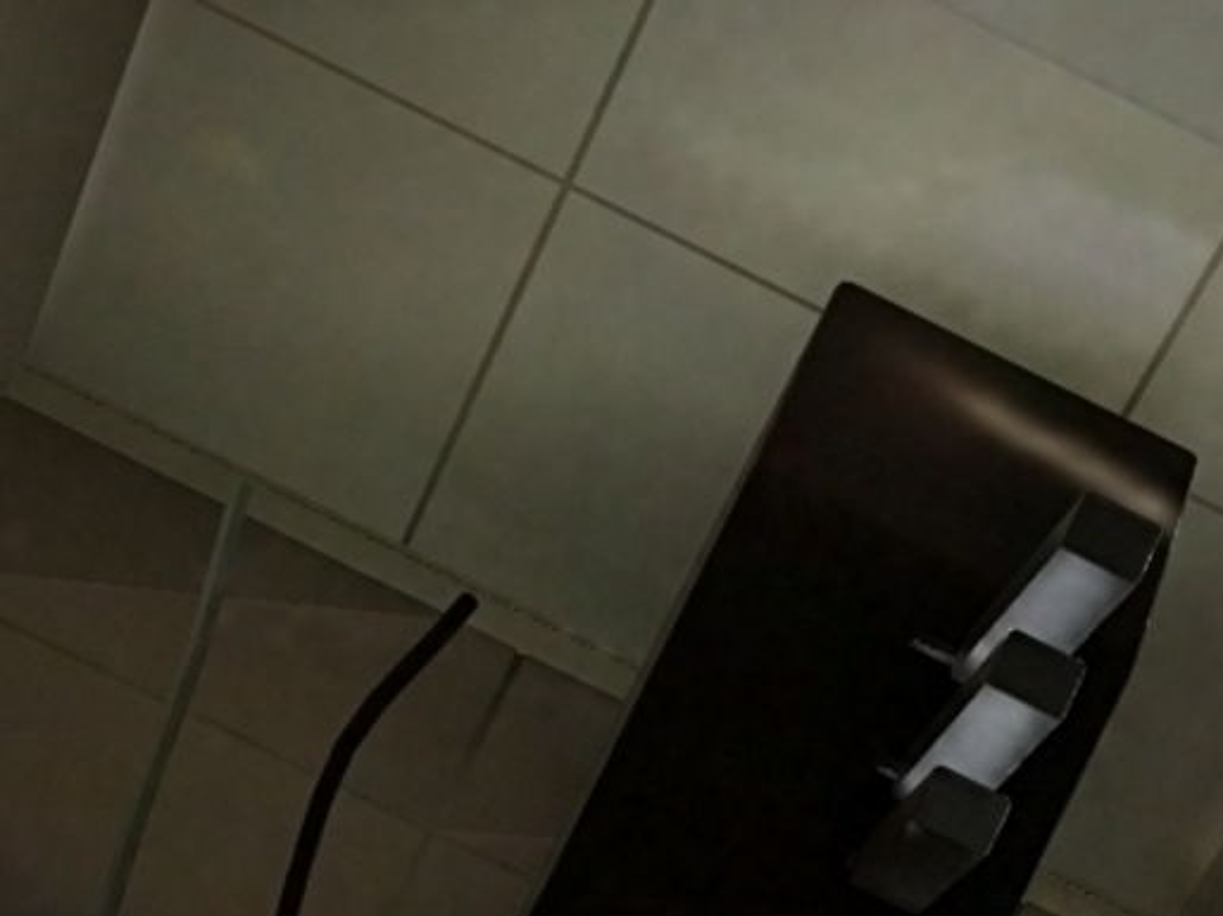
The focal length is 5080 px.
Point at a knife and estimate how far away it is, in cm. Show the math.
Pixel: (1107, 569)
Endpoints: (1020, 568), (1082, 639)
Apparent size = sqrt((1082 - 1020)^2 + (639 - 568)^2) = 94 px
Real size: about 2.1 cm
Depth = focal length * real size / apparent size = 5080 * 2.1 / 94 = 113.5 cm
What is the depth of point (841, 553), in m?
1.170
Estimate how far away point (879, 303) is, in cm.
125.1
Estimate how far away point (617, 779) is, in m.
1.165
